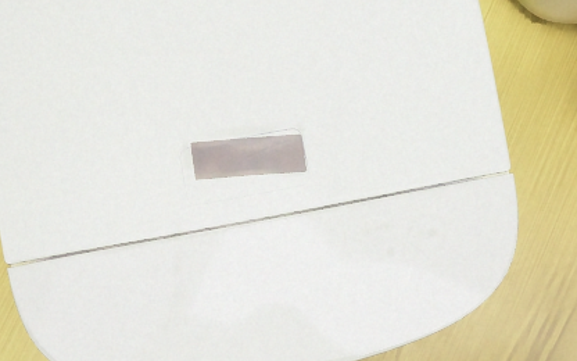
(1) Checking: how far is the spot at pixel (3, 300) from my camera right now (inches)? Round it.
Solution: 24 inches
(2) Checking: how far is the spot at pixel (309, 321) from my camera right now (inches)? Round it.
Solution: 17 inches
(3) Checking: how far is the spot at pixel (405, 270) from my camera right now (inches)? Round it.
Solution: 17 inches
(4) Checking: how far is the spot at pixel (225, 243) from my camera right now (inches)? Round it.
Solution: 17 inches
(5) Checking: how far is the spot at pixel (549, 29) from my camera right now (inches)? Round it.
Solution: 25 inches
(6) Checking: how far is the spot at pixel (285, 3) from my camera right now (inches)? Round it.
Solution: 18 inches
